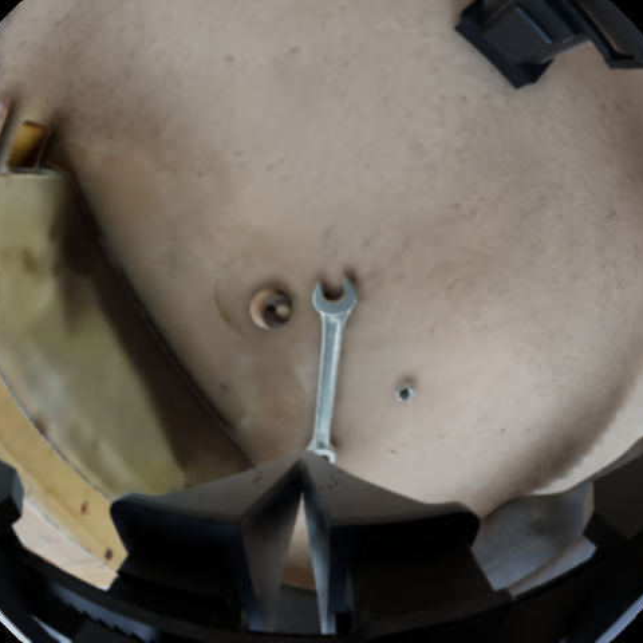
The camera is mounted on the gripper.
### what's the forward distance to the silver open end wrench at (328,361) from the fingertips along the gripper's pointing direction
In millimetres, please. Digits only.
83

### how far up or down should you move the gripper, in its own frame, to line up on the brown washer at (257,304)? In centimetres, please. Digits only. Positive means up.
5.9

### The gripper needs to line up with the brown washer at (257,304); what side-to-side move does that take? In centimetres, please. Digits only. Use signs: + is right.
-3.0

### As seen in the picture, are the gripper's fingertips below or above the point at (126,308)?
below

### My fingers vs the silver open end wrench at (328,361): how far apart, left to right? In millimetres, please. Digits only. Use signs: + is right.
13

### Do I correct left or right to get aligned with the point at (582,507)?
right

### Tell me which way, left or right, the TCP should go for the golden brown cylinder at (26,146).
left

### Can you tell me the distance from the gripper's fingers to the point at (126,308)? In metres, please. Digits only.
0.147

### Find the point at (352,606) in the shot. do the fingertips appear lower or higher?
higher

